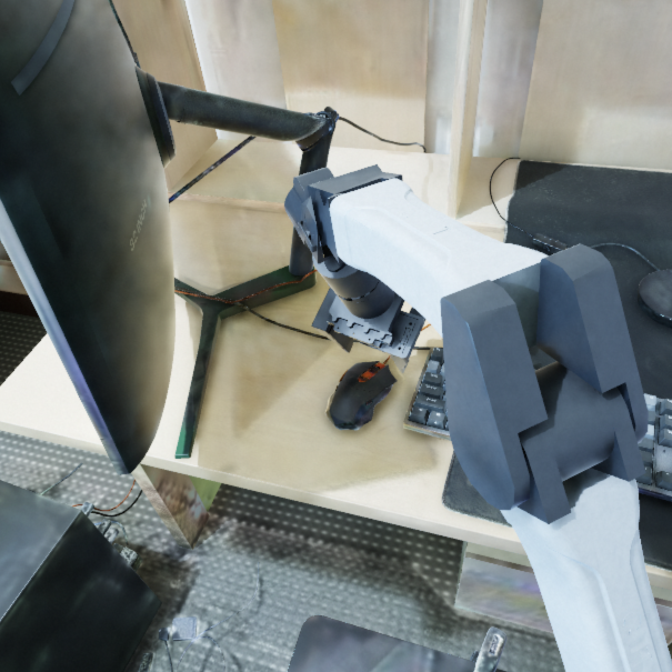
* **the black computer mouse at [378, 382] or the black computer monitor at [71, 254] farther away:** the black computer mouse
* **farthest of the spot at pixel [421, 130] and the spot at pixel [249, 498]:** the spot at pixel [249, 498]
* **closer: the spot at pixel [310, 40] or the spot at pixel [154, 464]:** the spot at pixel [154, 464]
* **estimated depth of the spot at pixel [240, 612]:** 133.2 centimetres
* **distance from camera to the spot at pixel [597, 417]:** 29.6 centimetres
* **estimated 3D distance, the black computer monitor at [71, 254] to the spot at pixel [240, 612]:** 117.5 centimetres
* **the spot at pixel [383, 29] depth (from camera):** 107.0 centimetres
